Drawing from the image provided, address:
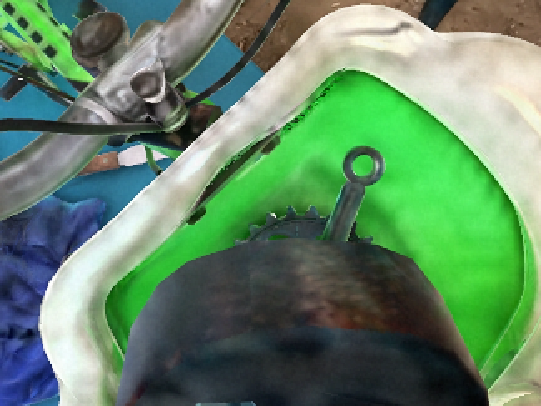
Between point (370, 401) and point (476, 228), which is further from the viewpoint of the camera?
point (476, 228)

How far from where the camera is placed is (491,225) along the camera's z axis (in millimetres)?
246

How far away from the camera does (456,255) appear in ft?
0.925

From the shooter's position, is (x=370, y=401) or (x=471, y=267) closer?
(x=370, y=401)

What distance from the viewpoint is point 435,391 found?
77mm

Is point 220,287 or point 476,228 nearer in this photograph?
point 220,287

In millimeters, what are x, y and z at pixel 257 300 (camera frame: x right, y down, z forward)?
(-2, 14, 74)

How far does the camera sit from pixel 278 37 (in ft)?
4.059

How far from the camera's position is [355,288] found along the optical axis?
0.077 metres

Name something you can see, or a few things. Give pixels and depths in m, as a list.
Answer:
- black chainring [305, 227]: 0.297 m

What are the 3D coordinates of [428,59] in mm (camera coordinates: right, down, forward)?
(59, -54, 203)

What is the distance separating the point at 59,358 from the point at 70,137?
0.082 meters

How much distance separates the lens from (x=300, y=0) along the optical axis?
1.242 m

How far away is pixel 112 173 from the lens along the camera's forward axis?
0.536m

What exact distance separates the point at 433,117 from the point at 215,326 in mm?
177

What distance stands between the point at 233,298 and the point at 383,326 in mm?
21

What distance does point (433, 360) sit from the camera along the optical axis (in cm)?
7.4

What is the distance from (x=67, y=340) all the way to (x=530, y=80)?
0.182m
